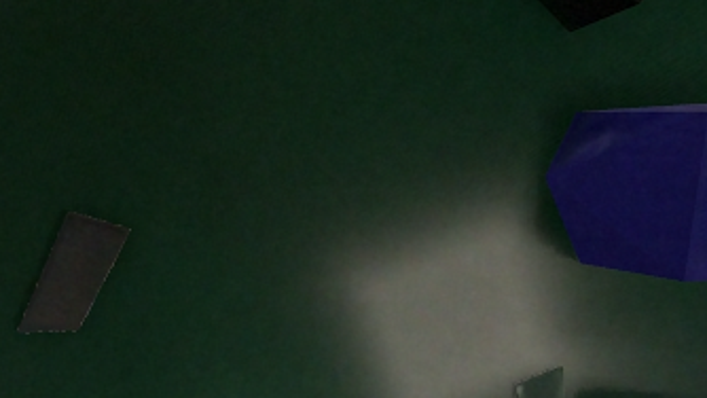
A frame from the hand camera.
From the camera, how far is the purple bin at [625, 183]?
A) 0.589 meters
B) 0.330 meters
C) 1.052 meters
Answer:
B) 0.330 meters
distance camera the point at [674, 202]
A) 0.317 meters
B) 0.546 meters
Answer:
A) 0.317 meters
depth from camera for the point at [689, 111]
A) 0.553 meters
B) 0.323 meters
C) 0.946 meters
Answer:
B) 0.323 meters
what depth is the point at [638, 151] at
A) 0.069 meters
B) 0.151 meters
C) 0.329 meters
D) 0.032 meters
Answer:
C) 0.329 meters
Depth estimate for the point at [578, 202], please.
A) 0.690 meters
B) 0.341 meters
C) 0.083 meters
D) 0.168 meters
Answer:
B) 0.341 meters
